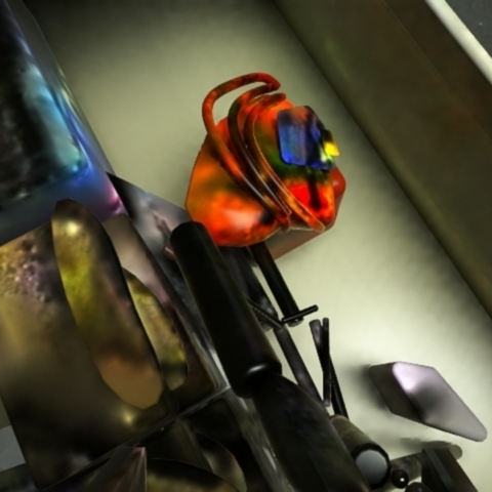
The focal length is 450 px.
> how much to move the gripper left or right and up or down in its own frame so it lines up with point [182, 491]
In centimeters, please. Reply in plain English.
To line the gripper up with point [182, 491] in its own frame, it should move 4.7cm left and 4.7cm down.
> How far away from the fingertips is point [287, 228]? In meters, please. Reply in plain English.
Right now, point [287, 228] is 0.136m from the gripper tips.
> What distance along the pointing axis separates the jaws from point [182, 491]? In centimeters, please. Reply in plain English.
Measured along the approach axis, the fingertips are short of point [182, 491] by 6.5cm.
